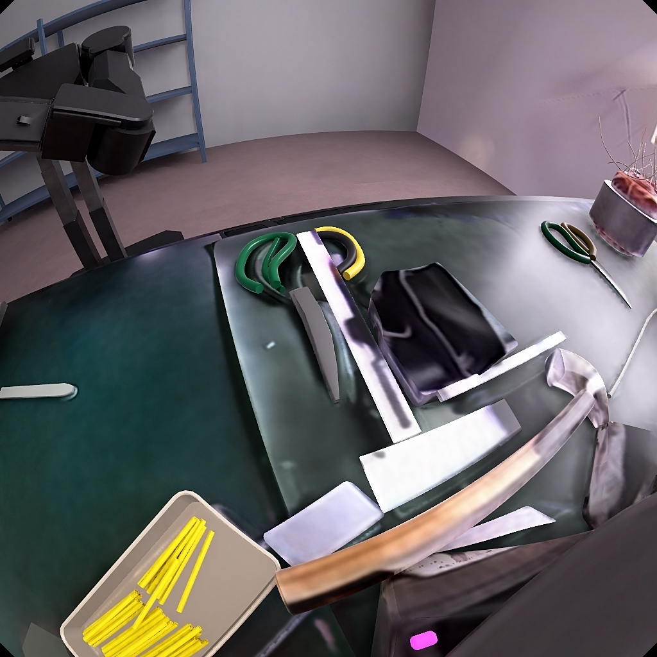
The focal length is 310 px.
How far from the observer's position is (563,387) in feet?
0.673

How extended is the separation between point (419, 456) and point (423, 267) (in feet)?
0.520

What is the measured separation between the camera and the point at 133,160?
384 millimetres

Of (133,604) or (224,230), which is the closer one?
(133,604)

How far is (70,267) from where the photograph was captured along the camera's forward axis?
1455mm

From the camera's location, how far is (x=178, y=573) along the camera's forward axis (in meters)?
0.128

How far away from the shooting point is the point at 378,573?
11.7cm

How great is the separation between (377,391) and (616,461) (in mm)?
205

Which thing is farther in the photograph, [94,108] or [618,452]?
[94,108]

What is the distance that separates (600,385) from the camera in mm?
190

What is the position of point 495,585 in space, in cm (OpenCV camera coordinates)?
(8.3, 12.8, 10.3)

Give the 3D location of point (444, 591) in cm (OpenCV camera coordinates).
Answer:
(5.5, 12.5, 10.4)

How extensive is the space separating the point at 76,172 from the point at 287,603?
3.300 feet

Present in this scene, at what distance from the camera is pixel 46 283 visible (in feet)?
4.487

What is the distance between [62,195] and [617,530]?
1109 millimetres

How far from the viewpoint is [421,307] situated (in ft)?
0.752

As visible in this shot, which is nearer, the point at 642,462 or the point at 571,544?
the point at 571,544
